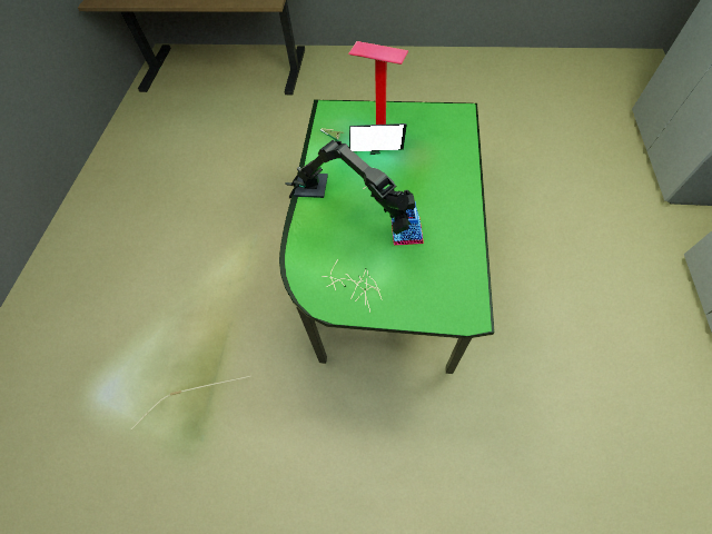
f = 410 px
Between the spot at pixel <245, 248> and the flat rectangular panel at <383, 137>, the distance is 4 ft.
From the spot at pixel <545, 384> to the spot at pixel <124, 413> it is 7 ft.
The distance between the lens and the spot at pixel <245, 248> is 9 ft.
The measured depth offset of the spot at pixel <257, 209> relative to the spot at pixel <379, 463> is 3 ft.
